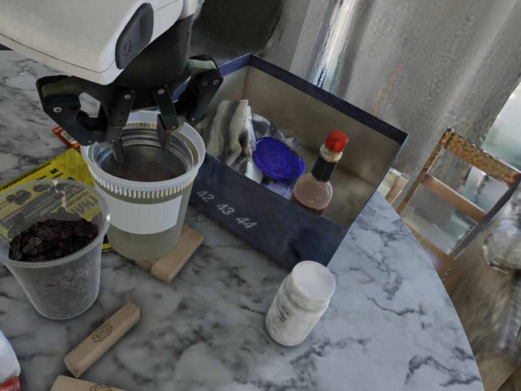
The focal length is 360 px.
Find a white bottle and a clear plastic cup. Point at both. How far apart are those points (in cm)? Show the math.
White bottle: at (279, 319), depth ≈ 38.0 cm
Clear plastic cup: at (70, 206), depth ≈ 32.2 cm
Difference across the image ≈ 22.3 cm
Depth difference = 38.0 - 32.2 = 5.8 cm
Straight-line distance = √(difference across the image² + depth difference²) = √(22.3² + 5.8²) = 23.0 cm
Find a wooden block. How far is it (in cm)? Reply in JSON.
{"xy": [85, 349], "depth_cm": 33.3}
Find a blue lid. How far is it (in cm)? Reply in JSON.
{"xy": [281, 159], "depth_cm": 54.4}
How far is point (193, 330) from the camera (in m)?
0.394
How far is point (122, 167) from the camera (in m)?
0.410
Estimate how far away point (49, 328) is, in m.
0.363
